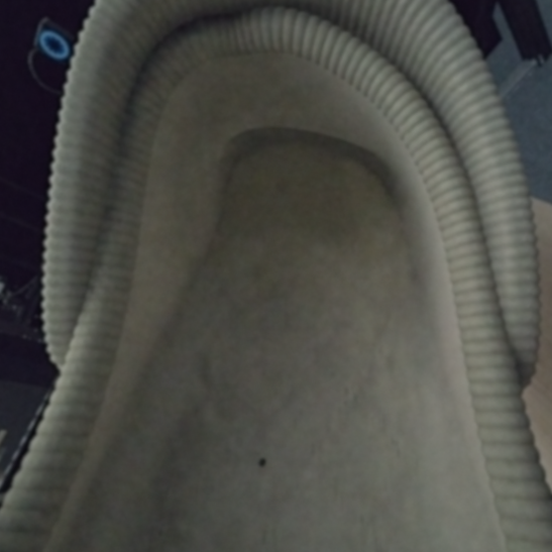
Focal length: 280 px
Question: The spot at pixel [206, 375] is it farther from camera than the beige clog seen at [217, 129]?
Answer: no

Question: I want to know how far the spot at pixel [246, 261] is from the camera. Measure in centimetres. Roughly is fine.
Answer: The depth is 12 cm.

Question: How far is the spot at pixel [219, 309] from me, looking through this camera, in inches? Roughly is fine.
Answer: 4 in, roughly.

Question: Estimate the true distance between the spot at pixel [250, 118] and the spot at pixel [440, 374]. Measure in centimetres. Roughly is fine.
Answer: Estimated: 10 cm.

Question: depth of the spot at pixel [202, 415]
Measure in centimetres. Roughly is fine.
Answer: Depth: 7 cm.

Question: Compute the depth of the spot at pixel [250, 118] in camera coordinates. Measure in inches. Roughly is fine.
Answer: Estimated at 4 in.

